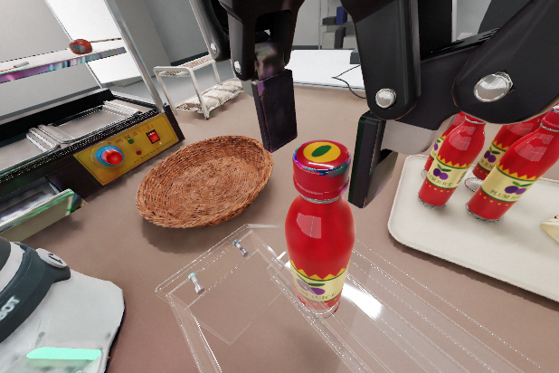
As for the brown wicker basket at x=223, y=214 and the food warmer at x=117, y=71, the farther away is the food warmer.
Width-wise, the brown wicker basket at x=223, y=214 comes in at 11.2 inches.
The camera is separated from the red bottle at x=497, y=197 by 12.4 inches.
